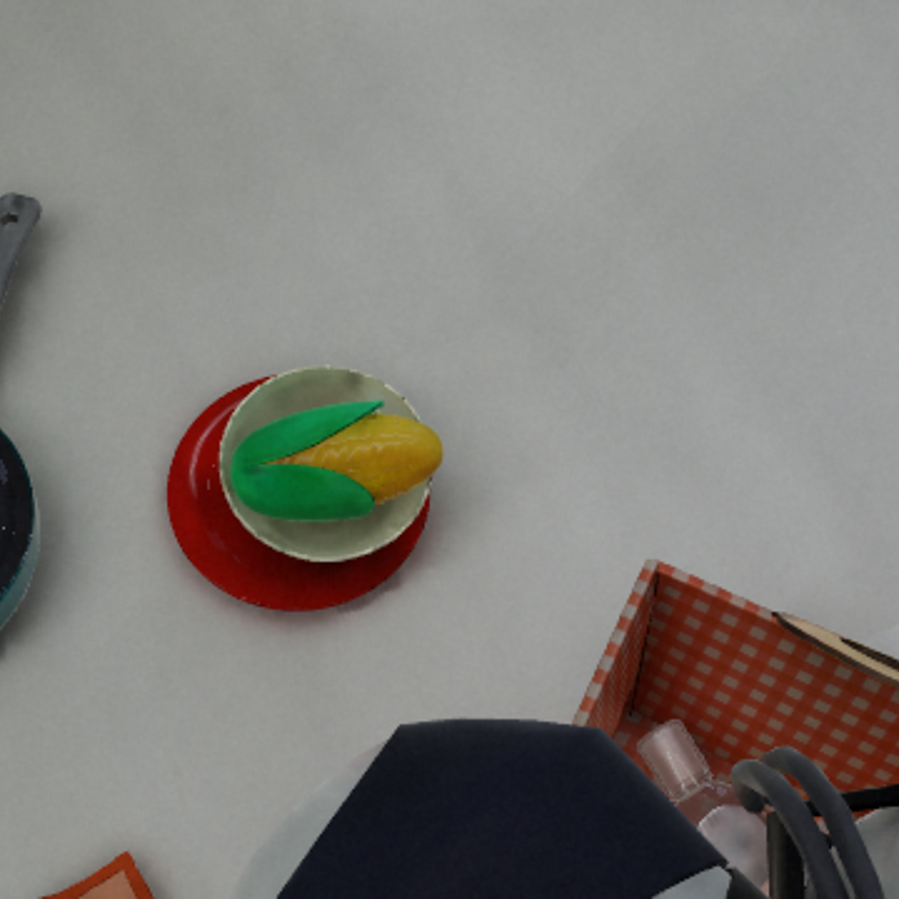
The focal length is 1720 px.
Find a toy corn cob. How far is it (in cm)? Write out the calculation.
Pixel: (283, 453)
Opposite edges: (230, 480), (441, 445)
Size in pixels = √((441 − 230)² + (480 − 445)²) = 214 px
True size ≈ 7.9 cm
Depth = focal length × true size ÷ size in pixels = 1720 × 7.9 ÷ 214 = 63.5 cm
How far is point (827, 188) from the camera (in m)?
0.785
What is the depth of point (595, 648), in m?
0.675
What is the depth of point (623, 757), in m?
0.278
